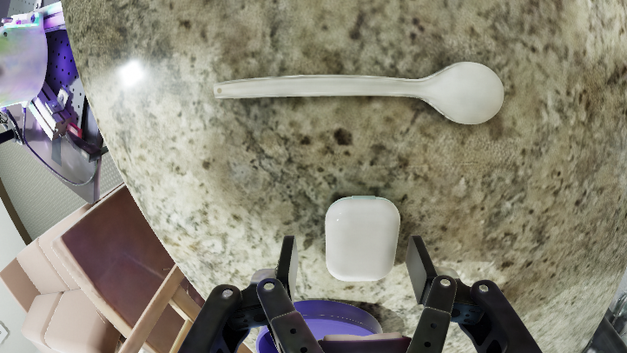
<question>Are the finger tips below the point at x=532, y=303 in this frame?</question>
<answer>No.</answer>
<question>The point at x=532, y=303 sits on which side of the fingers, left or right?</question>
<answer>From what I can see, right.</answer>
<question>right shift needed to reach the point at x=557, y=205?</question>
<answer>Yes</answer>
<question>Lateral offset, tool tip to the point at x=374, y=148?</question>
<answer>My estimate is 0.013 m to the right.</answer>
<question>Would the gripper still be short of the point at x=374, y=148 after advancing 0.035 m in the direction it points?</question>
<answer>No</answer>
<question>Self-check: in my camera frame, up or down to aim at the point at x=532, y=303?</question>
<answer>Should be down.</answer>
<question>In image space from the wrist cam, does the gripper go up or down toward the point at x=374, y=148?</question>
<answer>Up, as the camera sees it.</answer>
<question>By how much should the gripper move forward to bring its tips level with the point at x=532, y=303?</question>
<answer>The point at x=532, y=303 is 0.011 m ahead.</answer>
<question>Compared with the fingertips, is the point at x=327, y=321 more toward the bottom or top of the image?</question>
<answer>The point at x=327, y=321 is nearer the bottom of the image than the fingertips.</answer>
